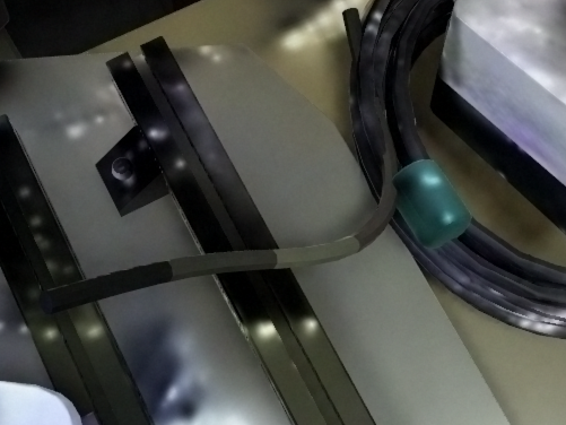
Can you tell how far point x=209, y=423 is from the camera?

I'd say 33.8 centimeters.

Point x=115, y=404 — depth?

Depth: 31.9 centimeters.

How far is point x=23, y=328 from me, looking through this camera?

It's about 34.8 centimeters away.

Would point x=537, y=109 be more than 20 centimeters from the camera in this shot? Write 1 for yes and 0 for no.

1

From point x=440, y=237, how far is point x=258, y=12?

Just about 12.8 centimeters.

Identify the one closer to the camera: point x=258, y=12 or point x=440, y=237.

That would be point x=440, y=237.

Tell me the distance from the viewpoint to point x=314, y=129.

About 37.0 centimeters from the camera.

